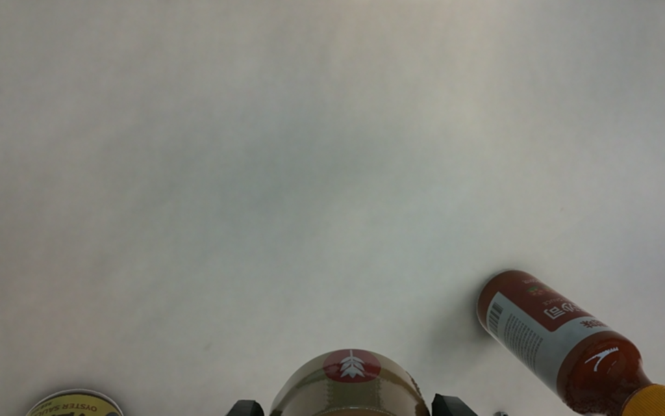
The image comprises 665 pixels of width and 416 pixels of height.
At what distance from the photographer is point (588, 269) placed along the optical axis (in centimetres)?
38.4

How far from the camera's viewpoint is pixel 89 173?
266mm

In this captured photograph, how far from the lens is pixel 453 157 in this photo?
0.323 metres

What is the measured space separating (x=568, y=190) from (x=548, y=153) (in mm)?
34

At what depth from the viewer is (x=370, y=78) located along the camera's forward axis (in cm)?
29.3

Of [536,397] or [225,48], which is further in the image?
[536,397]

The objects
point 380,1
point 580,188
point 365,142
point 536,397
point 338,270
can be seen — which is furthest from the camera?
point 536,397

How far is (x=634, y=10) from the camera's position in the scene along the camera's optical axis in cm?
32.8

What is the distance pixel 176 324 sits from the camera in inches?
12.01

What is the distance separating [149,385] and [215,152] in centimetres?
14.8

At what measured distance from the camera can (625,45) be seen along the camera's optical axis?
1.096 feet

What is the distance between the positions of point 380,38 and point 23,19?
0.177 metres

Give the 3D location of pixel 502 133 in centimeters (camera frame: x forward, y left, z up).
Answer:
(32.8, -10.8, 4.7)

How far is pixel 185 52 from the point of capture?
10.31 inches

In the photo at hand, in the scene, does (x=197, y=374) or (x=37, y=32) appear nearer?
(x=37, y=32)

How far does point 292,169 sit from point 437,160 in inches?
3.61

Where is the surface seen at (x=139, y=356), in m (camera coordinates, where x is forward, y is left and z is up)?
(0.304, 0.114, -0.088)
